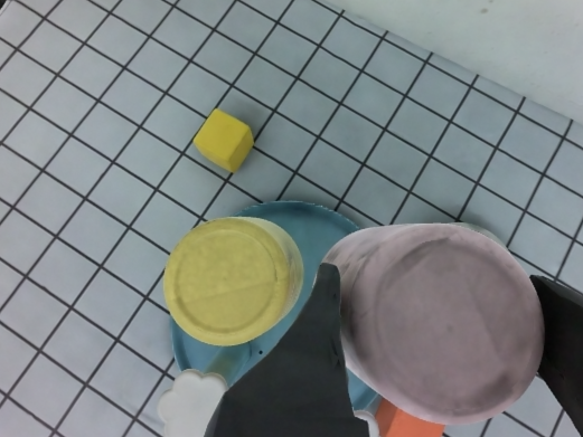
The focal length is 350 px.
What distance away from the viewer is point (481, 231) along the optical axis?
0.916ft

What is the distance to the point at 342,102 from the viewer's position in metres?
0.315

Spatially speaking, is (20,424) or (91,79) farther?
(91,79)

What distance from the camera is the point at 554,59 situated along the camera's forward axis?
0.882 ft

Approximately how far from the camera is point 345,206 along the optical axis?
30.1 cm

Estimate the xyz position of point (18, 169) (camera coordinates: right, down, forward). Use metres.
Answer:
(-0.239, -0.043, 0.306)

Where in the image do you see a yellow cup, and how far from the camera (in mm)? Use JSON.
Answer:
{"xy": [233, 302], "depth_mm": 155}

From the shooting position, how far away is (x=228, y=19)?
32.8 centimetres

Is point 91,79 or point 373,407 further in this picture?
point 91,79

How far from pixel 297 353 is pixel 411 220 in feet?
0.837

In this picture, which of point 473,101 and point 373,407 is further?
point 473,101

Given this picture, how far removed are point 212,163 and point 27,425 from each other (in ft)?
0.816

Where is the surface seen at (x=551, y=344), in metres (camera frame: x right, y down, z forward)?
(0.074, 0.036, 0.099)

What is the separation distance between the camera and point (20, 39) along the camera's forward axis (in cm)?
32.4

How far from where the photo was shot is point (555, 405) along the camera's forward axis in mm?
277

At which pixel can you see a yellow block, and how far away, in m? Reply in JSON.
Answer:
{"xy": [217, 146], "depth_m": 0.273}

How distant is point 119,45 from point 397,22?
0.862 ft

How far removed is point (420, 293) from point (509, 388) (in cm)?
3.4

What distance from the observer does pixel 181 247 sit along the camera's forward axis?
15.7 cm

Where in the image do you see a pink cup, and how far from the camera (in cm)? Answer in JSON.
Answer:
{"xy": [461, 319], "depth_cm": 10.0}
